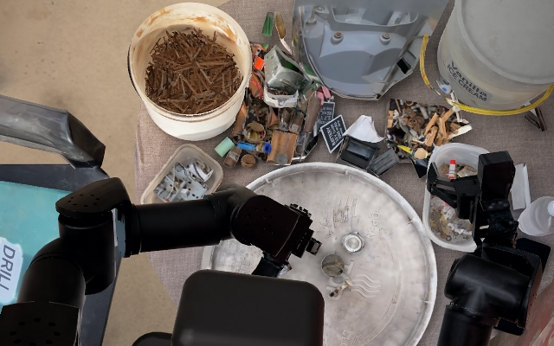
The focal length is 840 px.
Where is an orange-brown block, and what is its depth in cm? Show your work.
Pixel: (282, 150)
Edges: (278, 165), (285, 132)
Size in pixels = sqrt((285 - 278)^2 + (165 - 132)^2) = 34 px
Real size ≈ 6.6 cm
Distance from the camera = focal length * real size / size in pixels = 840 * 6.6 / 34 = 163.1 cm
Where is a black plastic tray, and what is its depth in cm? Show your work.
Pixel: (362, 153)
Edges: (343, 133), (377, 153)
Size in pixels = sqrt((377 - 343)^2 + (153 - 133)^2) = 39 px
Real size ≈ 8.1 cm
Distance from the camera = focal length * real size / size in pixels = 840 * 8.1 / 39 = 174.5 cm
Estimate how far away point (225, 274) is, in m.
0.871
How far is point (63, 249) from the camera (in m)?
1.165
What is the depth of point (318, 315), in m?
0.849
